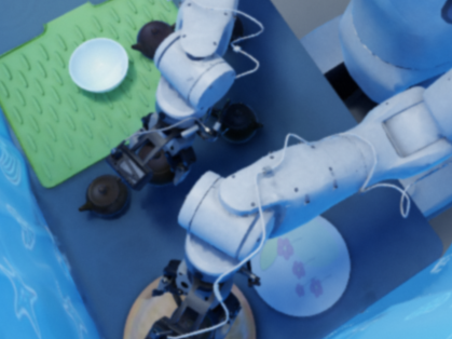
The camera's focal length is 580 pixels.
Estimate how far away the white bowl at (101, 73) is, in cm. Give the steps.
Physical size ≈ 11.0 cm
Edges: (69, 65), (128, 65)
Size in the image = 128 - 69 = 59 px
Distance = focal length · physical size / size in the image = 580 · 11.0 / 59 = 108.1 cm
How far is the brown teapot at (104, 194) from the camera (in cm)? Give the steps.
Physical size ≈ 7.7 cm
Edges: (85, 190), (128, 199)
Size in the image = √((128 - 85)² + (199 - 190)²) = 44 px
Distance = focal length · physical size / size in the image = 580 · 7.7 / 44 = 101.5 cm
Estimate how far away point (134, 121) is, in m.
1.131
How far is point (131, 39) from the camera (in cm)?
119.2
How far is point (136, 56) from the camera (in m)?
1.182
